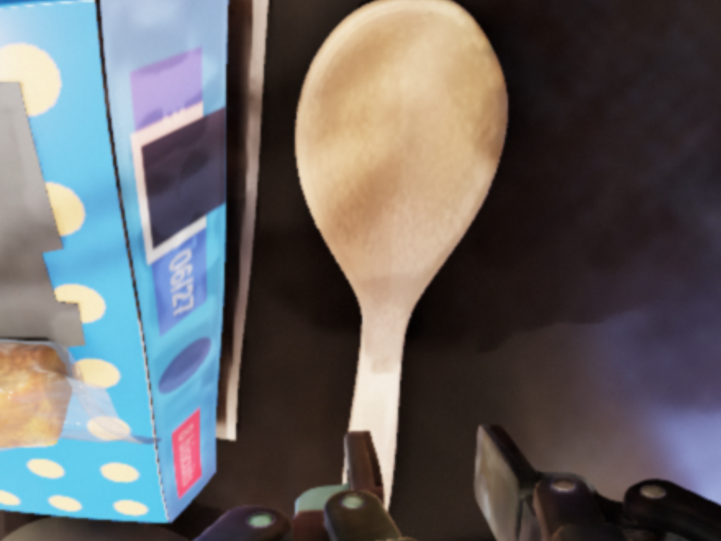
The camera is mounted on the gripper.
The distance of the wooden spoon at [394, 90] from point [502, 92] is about 2.4 centimetres.
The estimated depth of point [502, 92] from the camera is 13.6 centimetres.
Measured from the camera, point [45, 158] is 10.2 centimetres away.
